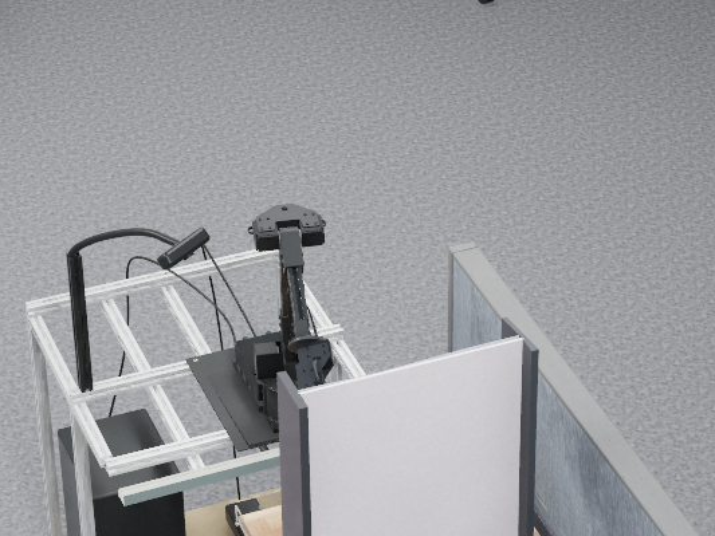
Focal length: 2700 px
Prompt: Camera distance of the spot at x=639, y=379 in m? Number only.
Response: 5.28

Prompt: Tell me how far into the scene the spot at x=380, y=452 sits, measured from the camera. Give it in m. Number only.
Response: 3.70

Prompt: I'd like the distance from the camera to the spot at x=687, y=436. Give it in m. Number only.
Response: 5.13

